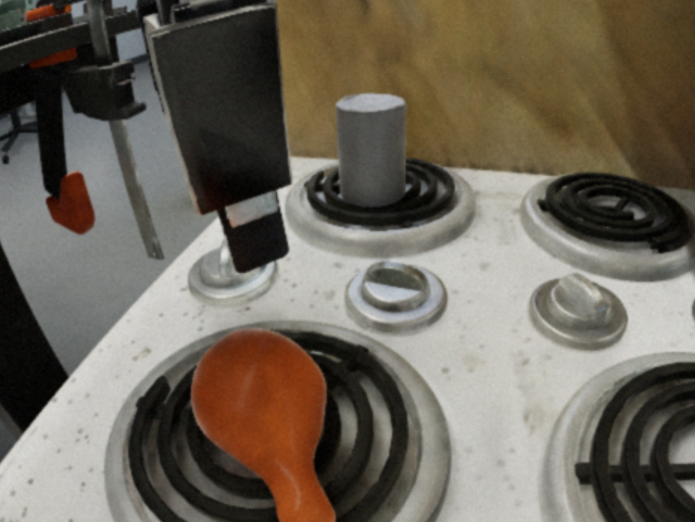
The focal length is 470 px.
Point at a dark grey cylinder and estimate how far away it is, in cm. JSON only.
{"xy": [375, 173], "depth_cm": 27.9}
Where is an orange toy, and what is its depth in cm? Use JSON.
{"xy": [267, 430], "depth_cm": 12.3}
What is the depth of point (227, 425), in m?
0.123
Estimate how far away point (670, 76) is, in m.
0.324
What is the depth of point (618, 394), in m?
0.158
